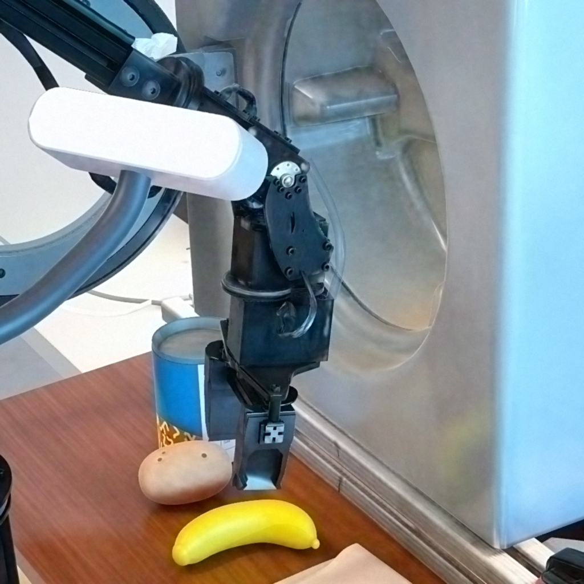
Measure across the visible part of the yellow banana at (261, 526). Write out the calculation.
True size ≈ 8.4 cm
Endpoints: (176, 538), (312, 520)
Size in the image = √((312 - 176)² + (538 - 520)²) = 137 px
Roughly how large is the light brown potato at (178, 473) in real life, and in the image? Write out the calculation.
True size ≈ 6.0 cm
Endpoints: (139, 481), (231, 463)
Size in the image = √((231 - 139)² + (481 - 463)²) = 94 px
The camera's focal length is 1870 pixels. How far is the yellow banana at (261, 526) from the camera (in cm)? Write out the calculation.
Depth = focal length · true size / size in the image = 1870 · 8.4 / 137 = 114.7 cm
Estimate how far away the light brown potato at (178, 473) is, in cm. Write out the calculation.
Depth = focal length · true size / size in the image = 1870 · 6.0 / 94 = 119.4 cm
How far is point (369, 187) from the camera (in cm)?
128.1
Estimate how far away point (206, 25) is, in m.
1.227
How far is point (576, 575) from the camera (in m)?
1.018
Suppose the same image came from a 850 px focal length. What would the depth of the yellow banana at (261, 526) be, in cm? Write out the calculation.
Depth = focal length · true size / size in the image = 850 · 8.4 / 137 = 52.1 cm
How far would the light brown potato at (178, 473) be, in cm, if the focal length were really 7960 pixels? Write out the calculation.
Depth = focal length · true size / size in the image = 7960 · 6.0 / 94 = 508.1 cm
